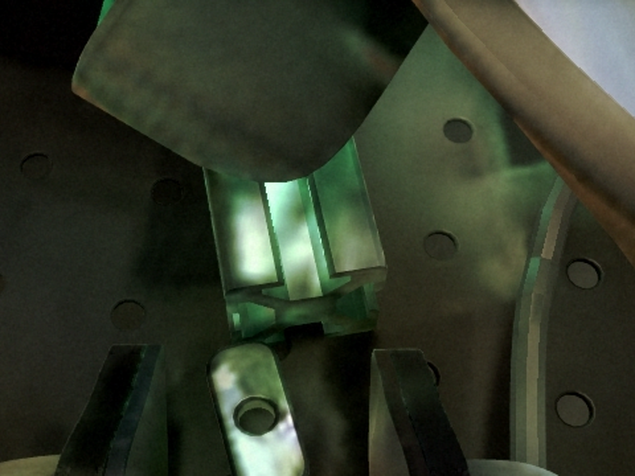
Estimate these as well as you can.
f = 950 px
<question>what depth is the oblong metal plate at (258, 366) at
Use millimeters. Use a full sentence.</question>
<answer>The camera sees the oblong metal plate at (258, 366) at a depth of 155 millimeters.</answer>
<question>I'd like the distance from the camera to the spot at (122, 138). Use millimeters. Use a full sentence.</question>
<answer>Relative to the camera, the spot at (122, 138) sits at a depth of 181 millimeters.</answer>
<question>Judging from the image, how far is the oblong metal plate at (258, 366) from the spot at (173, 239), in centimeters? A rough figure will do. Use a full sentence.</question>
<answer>The spot at (173, 239) lies at a distance from the oblong metal plate at (258, 366) of about 3 centimeters.</answer>
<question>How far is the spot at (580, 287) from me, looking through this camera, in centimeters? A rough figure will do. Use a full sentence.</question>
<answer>The camera sees the spot at (580, 287) at a depth of 17 centimeters.</answer>
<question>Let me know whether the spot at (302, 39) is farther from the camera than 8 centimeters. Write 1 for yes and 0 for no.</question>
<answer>1</answer>
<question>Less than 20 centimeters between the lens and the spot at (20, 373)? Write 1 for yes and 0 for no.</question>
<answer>1</answer>
